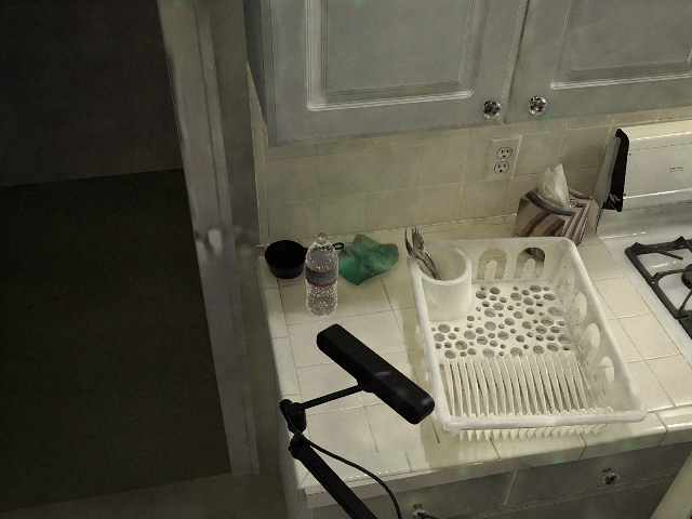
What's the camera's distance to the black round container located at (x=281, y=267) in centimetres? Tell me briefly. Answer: About 156cm.
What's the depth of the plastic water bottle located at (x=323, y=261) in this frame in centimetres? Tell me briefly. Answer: Maybe 135cm.
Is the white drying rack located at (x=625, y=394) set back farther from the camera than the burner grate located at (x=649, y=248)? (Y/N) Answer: N
